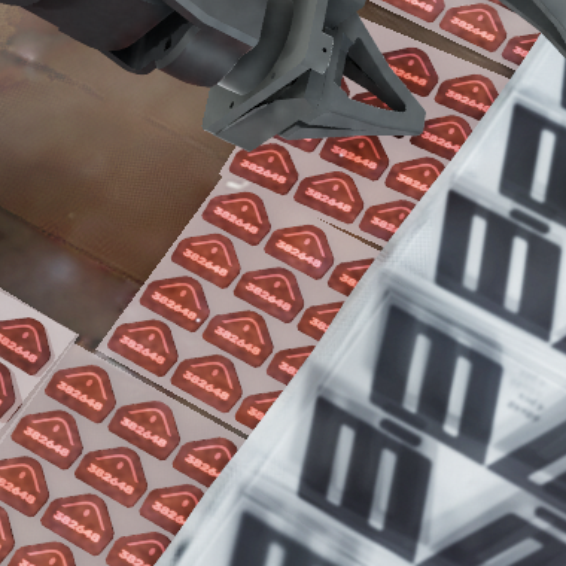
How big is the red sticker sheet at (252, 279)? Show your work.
Physical size ~ 12.2 cm
Edges: (174, 394), (299, 210)
Size in pixels = sqrt((299 - 174)**2 + (394 - 210)**2) = 222 px
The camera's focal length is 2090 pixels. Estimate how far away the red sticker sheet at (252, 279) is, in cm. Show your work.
Distance from the camera = focal length * physical size / size in pixels = 2090 * 12.2 / 222 = 114.9 cm
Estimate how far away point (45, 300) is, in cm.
110.2
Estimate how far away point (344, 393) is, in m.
1.065
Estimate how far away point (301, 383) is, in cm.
106.9
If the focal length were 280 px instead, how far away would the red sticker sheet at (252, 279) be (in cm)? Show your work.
Distance from the camera = focal length * physical size / size in pixels = 280 * 12.2 / 222 = 15.4 cm
